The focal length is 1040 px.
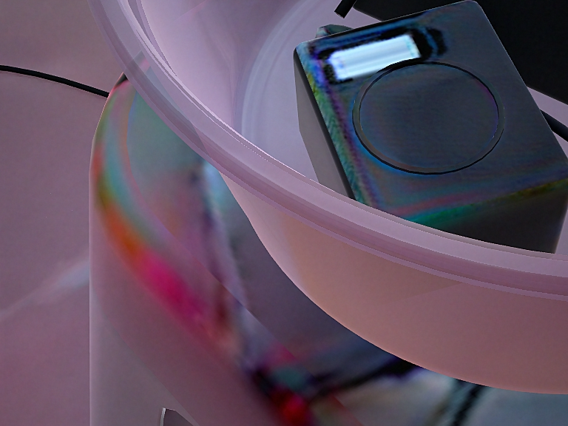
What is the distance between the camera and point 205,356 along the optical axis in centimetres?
30.2

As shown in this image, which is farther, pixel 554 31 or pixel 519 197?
pixel 554 31

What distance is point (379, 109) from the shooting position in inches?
10.80

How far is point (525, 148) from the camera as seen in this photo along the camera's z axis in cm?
26.4

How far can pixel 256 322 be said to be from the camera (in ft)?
0.947

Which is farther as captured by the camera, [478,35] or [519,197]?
[478,35]

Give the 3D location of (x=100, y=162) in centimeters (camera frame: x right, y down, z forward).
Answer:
(-5.8, -1.6, 33.0)

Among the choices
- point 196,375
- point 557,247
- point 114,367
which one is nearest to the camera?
point 557,247

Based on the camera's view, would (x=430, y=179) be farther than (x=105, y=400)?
No

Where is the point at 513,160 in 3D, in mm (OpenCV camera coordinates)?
(58, -13, 262)

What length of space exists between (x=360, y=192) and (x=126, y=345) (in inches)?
5.47

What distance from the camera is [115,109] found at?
0.338m

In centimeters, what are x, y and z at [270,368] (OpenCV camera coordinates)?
(-0.4, 4.2, 28.2)

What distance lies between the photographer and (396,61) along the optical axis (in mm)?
284

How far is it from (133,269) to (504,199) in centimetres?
11.7

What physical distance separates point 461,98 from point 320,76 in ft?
0.127

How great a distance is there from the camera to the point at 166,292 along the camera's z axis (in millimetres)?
305

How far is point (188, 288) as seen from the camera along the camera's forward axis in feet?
0.981

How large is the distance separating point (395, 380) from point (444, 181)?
0.056 metres

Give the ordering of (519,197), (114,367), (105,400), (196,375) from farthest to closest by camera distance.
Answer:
(105,400)
(114,367)
(196,375)
(519,197)

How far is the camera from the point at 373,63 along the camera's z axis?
284 mm

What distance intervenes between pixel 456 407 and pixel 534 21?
0.114 metres

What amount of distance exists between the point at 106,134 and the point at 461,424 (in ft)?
0.480
